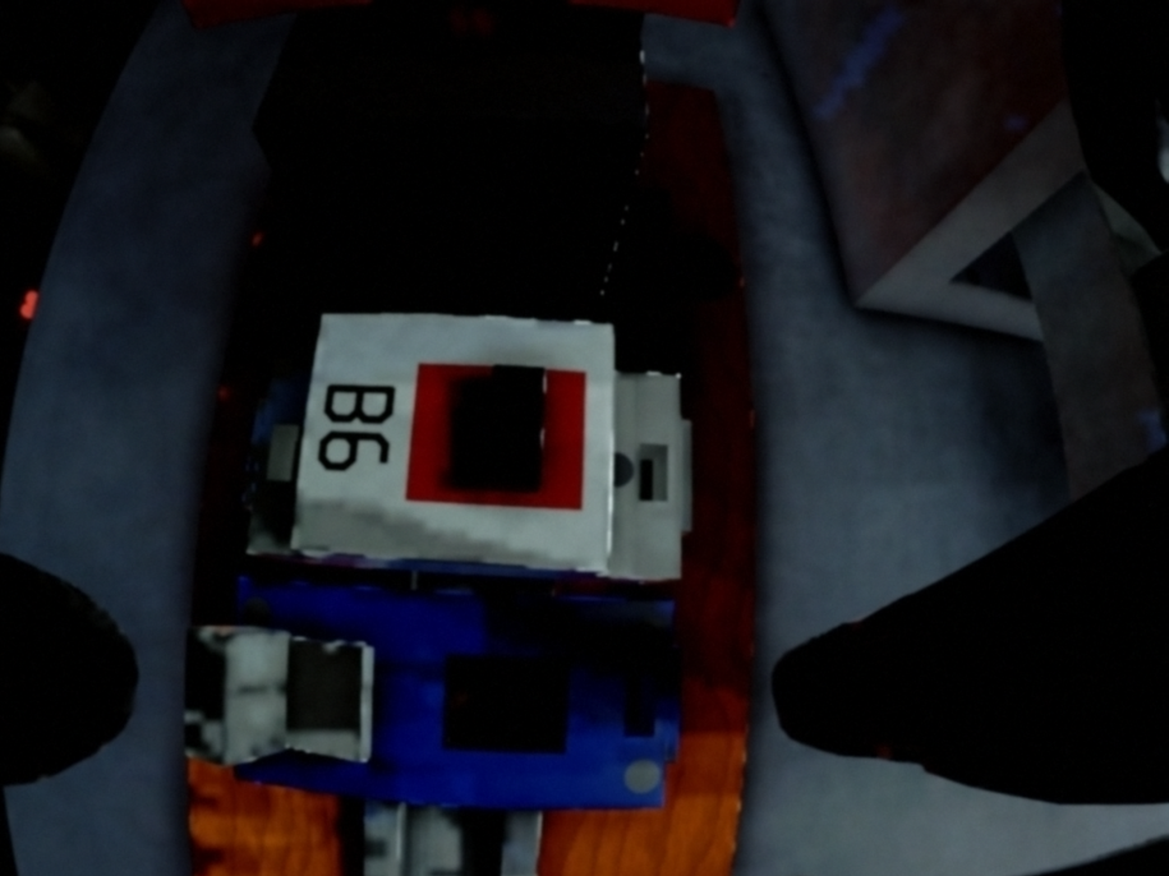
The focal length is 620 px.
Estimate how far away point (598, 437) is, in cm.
8.5
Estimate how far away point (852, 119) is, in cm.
12.9
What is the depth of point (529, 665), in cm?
10.9
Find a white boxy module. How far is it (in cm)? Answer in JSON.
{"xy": [405, 418], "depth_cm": 8.5}
